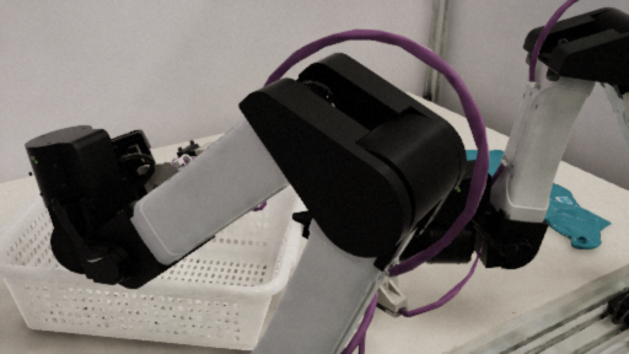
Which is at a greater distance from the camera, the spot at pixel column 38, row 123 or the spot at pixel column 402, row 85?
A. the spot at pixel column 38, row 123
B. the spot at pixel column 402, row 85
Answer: B.
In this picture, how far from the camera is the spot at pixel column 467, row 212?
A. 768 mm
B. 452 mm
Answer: B.
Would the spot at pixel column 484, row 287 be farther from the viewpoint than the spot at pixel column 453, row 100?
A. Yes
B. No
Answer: B.
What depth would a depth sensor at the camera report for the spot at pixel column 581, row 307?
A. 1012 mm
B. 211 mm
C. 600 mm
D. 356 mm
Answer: A.
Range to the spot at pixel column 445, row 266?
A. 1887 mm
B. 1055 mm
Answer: B.
